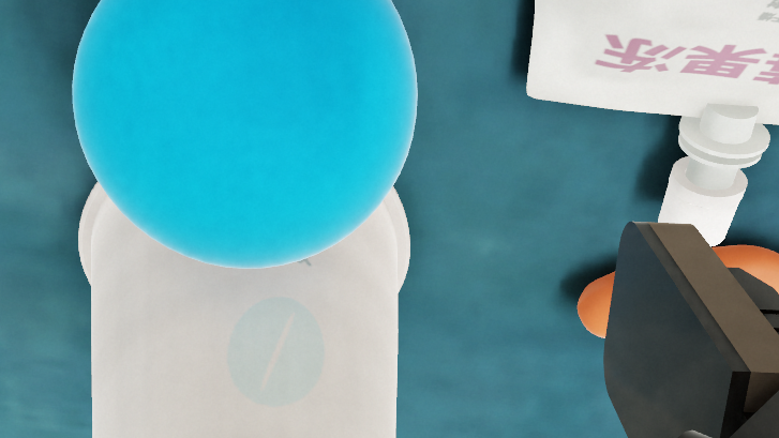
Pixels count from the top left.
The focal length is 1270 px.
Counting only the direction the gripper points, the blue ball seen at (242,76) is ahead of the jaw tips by 5 centimeters.
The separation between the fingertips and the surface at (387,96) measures 7 centimeters.
